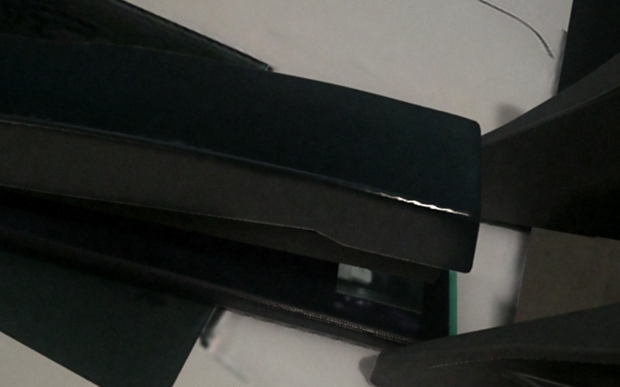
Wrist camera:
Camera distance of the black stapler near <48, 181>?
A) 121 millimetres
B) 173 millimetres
B) 173 millimetres
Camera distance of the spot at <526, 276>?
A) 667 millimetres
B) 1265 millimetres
B) 1265 millimetres
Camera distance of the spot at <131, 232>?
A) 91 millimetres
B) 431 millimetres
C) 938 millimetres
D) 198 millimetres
D) 198 millimetres
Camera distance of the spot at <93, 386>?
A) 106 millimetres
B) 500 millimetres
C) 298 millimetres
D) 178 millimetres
D) 178 millimetres
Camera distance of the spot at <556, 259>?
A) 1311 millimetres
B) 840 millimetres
A) 1311 millimetres
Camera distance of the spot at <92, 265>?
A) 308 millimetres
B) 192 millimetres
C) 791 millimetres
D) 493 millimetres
B) 192 millimetres
